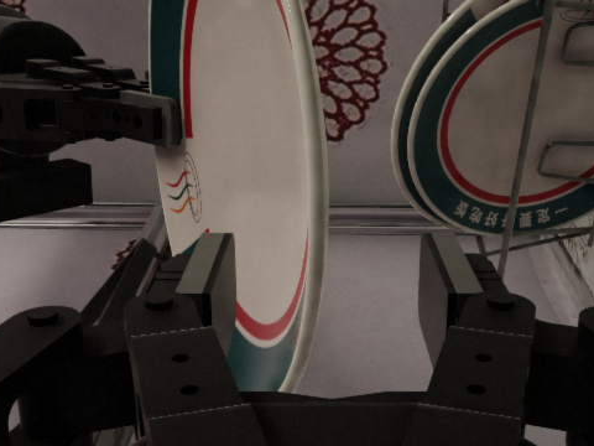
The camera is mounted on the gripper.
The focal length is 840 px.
**Question:** Give the depth of the spot at pixel column 261, row 312 relative to the camera.
**Answer:** 31.4 cm from the camera.

**Question:** Report the point-to-point distance between the spot at pixel column 31, row 190 and the metal wire dish rack at column 520, row 166.
**Answer:** 28.7 cm

**Question:** How much extra depth does the spot at pixel column 332, row 231 have over the metal wire dish rack at column 520, row 166?
**Answer:** The gap is 46.6 cm.

